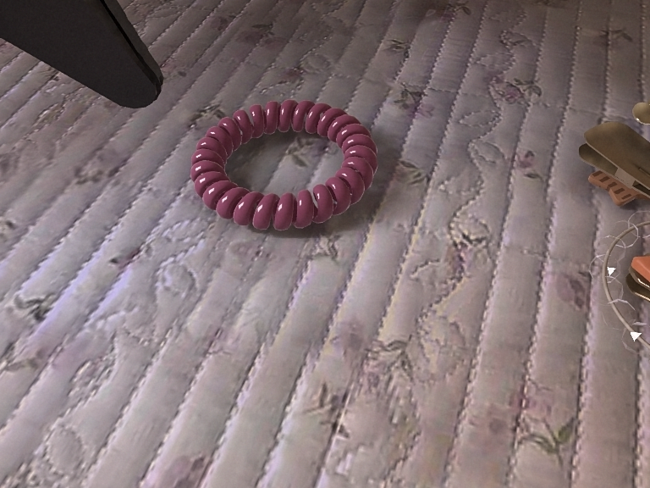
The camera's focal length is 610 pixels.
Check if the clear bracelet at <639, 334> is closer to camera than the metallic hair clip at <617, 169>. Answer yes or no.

yes

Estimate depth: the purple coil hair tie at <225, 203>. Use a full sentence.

Seen from the camera, the purple coil hair tie at <225, 203> lies at a depth of 16.4cm.

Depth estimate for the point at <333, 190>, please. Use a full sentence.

The picture puts the point at <333, 190> at a depth of 16.5cm.

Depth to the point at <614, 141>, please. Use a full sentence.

The picture puts the point at <614, 141> at a depth of 16.6cm.

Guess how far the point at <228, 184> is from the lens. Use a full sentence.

In this image, the depth of the point at <228, 184> is roughly 16.8cm.

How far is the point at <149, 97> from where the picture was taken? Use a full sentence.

The depth of the point at <149, 97> is 10.2cm.

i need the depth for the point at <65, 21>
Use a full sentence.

The point at <65, 21> is at a depth of 8.8cm.

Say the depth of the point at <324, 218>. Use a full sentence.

The point at <324, 218> is at a depth of 16.5cm.

